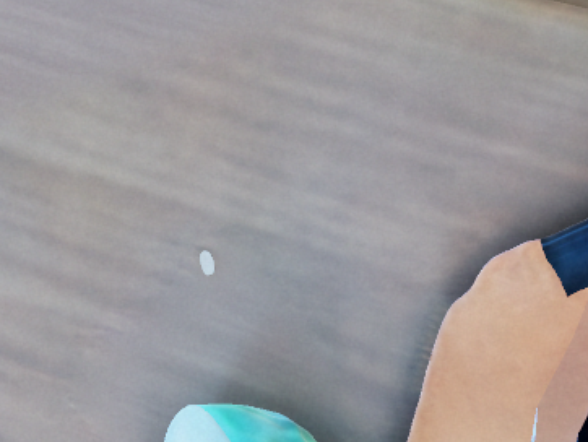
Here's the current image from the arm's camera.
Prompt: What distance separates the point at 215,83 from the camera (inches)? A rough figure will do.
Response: 9 in

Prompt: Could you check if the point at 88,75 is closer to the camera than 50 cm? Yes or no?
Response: Yes

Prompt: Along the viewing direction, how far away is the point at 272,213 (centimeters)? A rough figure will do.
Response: 24 cm

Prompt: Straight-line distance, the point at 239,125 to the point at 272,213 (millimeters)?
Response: 21 mm

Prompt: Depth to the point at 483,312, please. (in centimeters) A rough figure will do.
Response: 21 cm

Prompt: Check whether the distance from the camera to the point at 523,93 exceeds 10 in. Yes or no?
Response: No

